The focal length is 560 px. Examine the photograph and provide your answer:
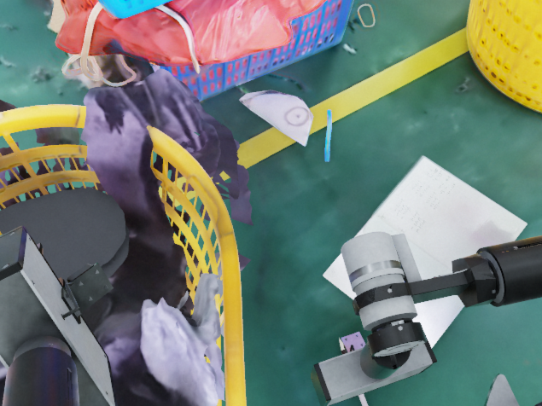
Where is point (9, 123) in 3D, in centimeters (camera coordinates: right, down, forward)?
(-32.3, -9.9, 68.8)

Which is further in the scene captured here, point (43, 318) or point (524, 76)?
point (524, 76)

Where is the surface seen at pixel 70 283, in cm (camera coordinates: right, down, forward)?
(-16.1, 6.5, 44.5)

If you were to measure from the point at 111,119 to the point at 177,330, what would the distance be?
262 millimetres

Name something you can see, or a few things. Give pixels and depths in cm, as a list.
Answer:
- light blue strip [329,139]: 100.6 cm
- yellow basket [231,319]: 57.0 cm

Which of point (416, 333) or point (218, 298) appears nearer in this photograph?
point (416, 333)

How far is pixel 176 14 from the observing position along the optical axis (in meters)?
0.799

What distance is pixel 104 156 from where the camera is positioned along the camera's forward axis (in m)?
0.703

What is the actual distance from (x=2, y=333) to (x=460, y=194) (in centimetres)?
77.6

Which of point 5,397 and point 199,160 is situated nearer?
point 5,397

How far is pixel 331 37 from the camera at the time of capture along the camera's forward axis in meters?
1.066

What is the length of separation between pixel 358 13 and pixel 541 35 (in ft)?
1.268

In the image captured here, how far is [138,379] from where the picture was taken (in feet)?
2.096

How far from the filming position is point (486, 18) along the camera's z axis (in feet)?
3.137

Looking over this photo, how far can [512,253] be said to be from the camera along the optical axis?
0.560m

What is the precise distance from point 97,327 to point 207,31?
1.437 feet

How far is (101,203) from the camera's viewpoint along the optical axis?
2.504 feet

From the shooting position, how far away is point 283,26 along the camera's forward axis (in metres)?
0.836
